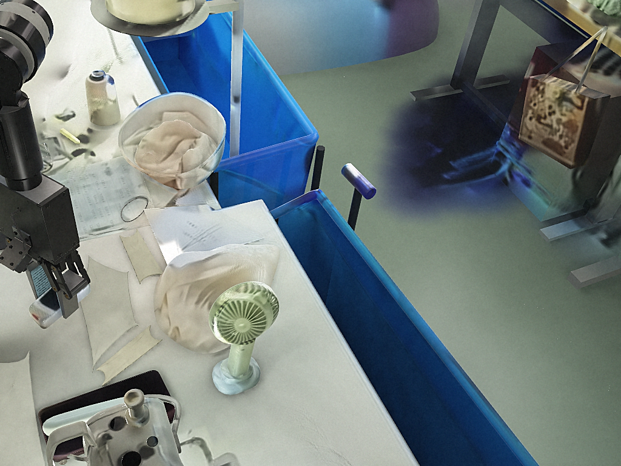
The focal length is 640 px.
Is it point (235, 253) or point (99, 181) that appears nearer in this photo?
point (235, 253)

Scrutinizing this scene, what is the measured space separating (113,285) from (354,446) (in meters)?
0.417

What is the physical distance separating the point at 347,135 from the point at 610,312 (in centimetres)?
115.4

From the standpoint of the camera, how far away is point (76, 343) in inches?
34.29

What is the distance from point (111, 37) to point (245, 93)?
337 millimetres

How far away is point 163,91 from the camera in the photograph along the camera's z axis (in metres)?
1.420

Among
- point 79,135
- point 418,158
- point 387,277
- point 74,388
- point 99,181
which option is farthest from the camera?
point 418,158

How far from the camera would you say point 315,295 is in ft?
3.194

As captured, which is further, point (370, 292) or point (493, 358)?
point (493, 358)

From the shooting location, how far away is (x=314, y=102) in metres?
2.690

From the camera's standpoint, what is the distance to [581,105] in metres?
1.761

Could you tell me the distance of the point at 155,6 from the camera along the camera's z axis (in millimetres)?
917

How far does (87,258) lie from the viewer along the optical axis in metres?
0.976

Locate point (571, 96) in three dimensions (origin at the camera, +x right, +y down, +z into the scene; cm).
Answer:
(72.9, -38.2, 178.4)

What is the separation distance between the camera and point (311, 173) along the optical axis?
7.768 feet

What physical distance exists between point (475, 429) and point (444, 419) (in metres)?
0.063

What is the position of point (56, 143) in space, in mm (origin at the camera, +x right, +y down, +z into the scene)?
(-469, -165, 1182)
